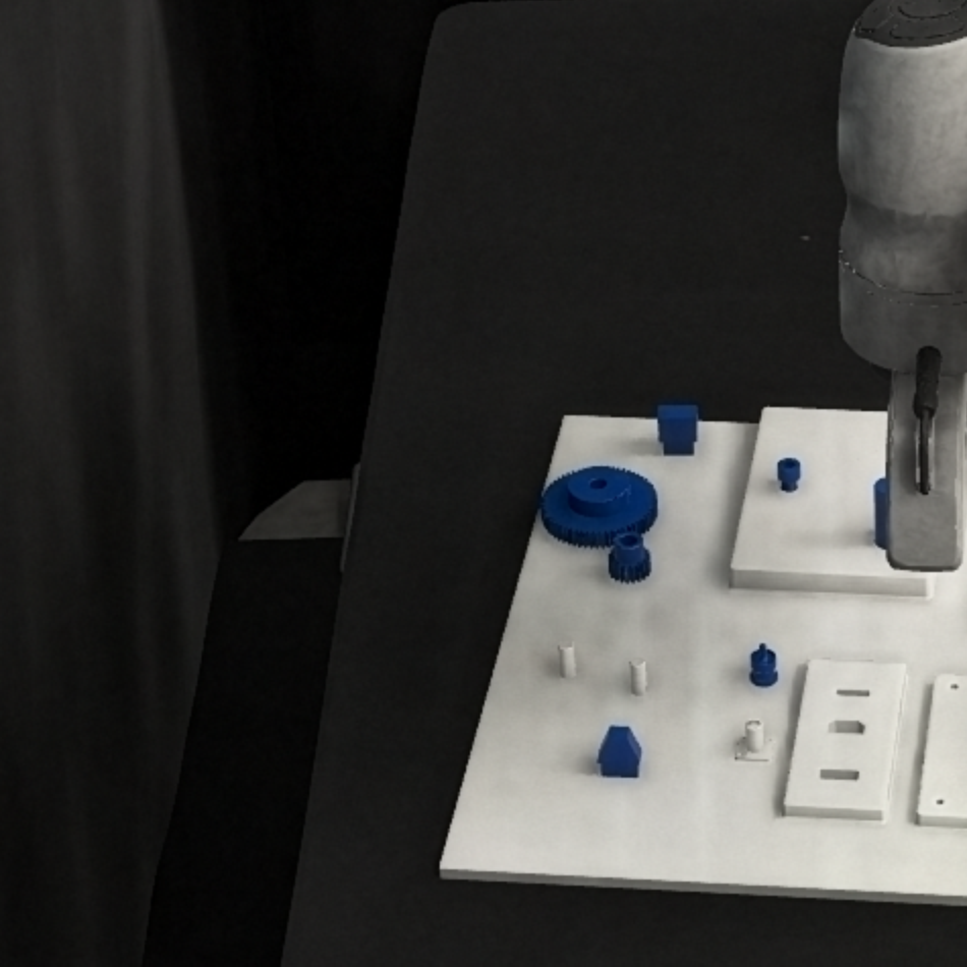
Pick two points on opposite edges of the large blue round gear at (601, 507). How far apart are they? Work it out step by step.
Real span ≈ 6.2 cm
Endpoints: (541, 507), (657, 507)
Apparent span = 657 - 541 = 116 px
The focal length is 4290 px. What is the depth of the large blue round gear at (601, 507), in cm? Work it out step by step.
Depth = focal length * real span / apparent span = 4290 * 6.2 / 116 = 229.3 cm
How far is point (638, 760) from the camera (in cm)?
210.3
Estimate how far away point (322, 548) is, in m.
3.620
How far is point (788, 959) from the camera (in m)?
2.007
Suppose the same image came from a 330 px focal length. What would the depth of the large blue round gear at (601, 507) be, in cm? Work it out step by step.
Depth = focal length * real span / apparent span = 330 * 6.2 / 116 = 17.6 cm
